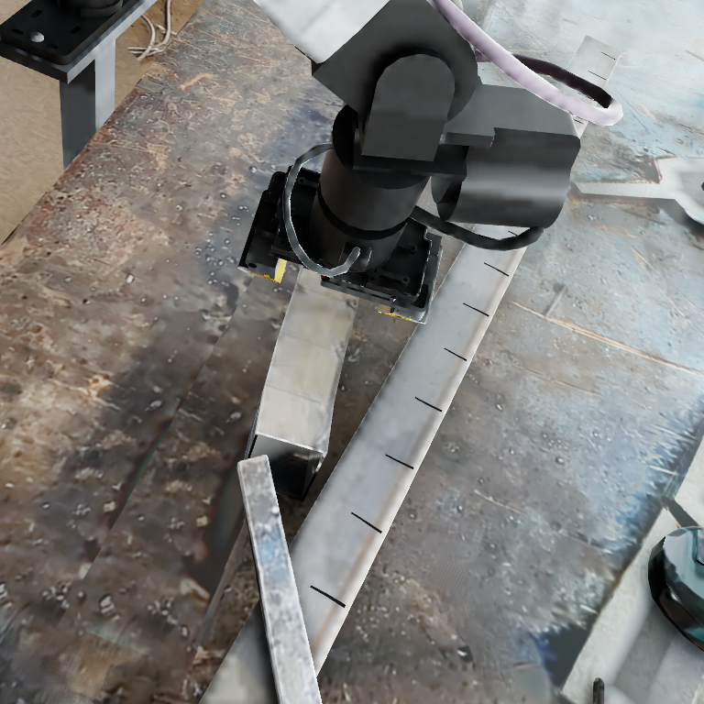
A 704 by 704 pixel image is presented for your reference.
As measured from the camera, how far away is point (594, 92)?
431mm

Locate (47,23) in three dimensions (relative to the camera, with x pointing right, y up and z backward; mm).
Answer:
(-286, 308, -745)

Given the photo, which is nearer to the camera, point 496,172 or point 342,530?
point 496,172

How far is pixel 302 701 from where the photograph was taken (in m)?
0.403

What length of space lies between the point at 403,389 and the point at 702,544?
231mm

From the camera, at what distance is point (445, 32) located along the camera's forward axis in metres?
0.332

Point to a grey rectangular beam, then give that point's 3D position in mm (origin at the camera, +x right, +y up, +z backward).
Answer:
(396, 440), at (29, -58, -522)

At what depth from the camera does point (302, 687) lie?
1.335ft

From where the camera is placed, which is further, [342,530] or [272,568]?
[342,530]

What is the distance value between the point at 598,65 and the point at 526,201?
560mm

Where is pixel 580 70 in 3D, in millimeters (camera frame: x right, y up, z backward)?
(252, 310, -874)

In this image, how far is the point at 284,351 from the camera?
0.522 meters

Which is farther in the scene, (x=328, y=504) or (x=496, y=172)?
(x=328, y=504)

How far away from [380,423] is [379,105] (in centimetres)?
23.5

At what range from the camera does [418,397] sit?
0.548 m

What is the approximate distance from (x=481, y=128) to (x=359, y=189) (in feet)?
0.220

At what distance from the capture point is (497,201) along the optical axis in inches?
16.46

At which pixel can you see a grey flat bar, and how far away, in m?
(281, 650), 0.416 m

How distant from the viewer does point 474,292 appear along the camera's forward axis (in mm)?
623
